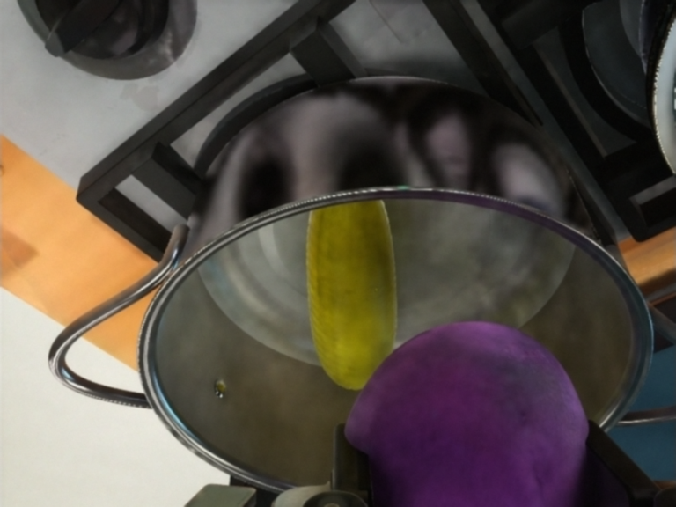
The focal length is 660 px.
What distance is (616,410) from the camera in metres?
0.18

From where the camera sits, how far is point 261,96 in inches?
7.72

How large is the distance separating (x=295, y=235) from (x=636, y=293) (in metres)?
0.11

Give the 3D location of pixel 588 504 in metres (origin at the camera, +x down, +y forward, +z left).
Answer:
(0.054, 0.141, -0.053)

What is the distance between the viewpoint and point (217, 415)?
0.670 ft

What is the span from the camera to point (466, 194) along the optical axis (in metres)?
0.13

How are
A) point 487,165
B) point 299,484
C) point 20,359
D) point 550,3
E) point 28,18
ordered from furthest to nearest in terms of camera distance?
point 20,359
point 299,484
point 28,18
point 550,3
point 487,165

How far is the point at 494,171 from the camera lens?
0.473 feet

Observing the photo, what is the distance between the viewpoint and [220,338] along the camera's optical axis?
220 millimetres

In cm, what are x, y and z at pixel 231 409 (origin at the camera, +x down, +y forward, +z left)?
(5.0, 21.1, 3.4)

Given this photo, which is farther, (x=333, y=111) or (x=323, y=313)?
(x=323, y=313)

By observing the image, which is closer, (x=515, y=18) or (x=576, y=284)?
(x=515, y=18)

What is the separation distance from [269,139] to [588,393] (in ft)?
0.38

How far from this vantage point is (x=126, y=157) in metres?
0.21

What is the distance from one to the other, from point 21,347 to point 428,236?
1.18 metres

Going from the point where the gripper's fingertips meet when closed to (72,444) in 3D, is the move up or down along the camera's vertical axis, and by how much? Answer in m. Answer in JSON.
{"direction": "down", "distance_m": 0.362}

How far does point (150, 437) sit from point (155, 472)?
0.478 feet

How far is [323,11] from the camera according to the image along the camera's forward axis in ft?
0.59

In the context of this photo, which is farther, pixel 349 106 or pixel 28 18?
pixel 28 18

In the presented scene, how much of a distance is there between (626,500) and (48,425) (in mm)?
1450

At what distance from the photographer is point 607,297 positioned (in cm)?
17.9

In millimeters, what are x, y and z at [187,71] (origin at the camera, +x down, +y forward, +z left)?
(-56, 204, 46)

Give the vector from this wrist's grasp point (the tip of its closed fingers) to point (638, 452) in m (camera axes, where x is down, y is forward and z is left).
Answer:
(0.017, 0.052, -0.067)

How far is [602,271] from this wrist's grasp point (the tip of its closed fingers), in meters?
0.06

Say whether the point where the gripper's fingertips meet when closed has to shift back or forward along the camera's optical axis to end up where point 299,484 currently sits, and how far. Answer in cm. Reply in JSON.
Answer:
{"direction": "forward", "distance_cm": 4.8}

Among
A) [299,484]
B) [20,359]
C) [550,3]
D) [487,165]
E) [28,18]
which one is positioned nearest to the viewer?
[487,165]

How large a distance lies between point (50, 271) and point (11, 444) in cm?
134.9
